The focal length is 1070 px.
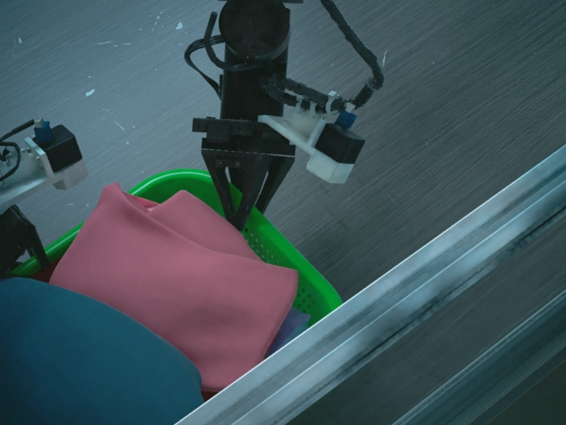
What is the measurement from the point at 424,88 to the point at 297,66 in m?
0.147

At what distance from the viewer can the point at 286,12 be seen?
2.958 feet

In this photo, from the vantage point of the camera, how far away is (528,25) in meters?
1.263

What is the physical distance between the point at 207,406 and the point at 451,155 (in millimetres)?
648

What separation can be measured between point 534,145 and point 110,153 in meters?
0.465

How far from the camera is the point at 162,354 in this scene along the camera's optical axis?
861 millimetres

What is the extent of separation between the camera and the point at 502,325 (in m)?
1.072

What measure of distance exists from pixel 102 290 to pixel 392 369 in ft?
1.008

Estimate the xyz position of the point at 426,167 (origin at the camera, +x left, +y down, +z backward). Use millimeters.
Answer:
(-156, -49, -1161)

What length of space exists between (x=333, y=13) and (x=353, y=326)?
0.319 meters

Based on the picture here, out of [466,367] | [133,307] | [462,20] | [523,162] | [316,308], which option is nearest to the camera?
[133,307]

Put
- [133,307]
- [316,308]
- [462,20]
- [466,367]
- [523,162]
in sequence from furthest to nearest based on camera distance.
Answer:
[462,20] → [523,162] → [466,367] → [316,308] → [133,307]

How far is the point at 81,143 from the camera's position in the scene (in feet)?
3.832

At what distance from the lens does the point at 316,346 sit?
61.3 cm

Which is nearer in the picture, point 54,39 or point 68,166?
point 68,166

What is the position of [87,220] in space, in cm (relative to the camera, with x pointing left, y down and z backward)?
(17.3, 0.7, -94.4)

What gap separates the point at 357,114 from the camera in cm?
119.4

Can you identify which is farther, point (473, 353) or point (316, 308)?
point (473, 353)

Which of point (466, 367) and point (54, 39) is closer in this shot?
point (466, 367)

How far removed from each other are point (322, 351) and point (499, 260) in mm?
131

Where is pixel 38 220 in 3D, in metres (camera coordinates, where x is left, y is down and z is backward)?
(0.256, 0.008, -1.119)

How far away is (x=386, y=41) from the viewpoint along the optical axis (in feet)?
4.092

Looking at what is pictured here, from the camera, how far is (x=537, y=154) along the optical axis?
1173 mm
